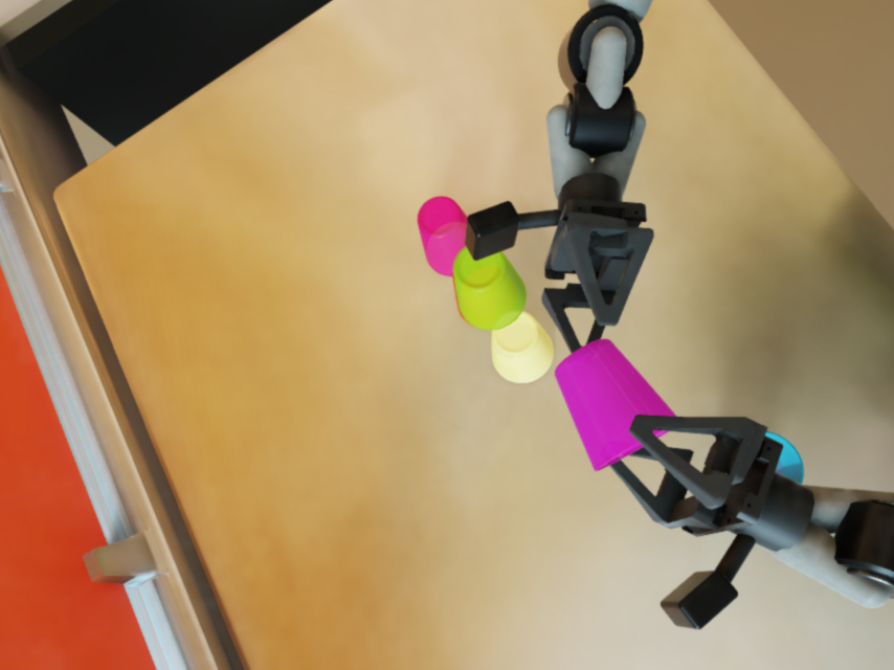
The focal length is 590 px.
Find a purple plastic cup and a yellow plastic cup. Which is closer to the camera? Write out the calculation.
Purple plastic cup: pixel (598, 418), depth ≈ 44.5 cm
Yellow plastic cup: pixel (516, 363), depth ≈ 66.8 cm
Compare the depths: 44.5 < 66.8
Closer: purple plastic cup
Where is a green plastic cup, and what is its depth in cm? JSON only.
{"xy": [491, 296], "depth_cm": 58.5}
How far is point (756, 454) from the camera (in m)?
0.406
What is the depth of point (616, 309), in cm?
45.2
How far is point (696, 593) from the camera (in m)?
0.417
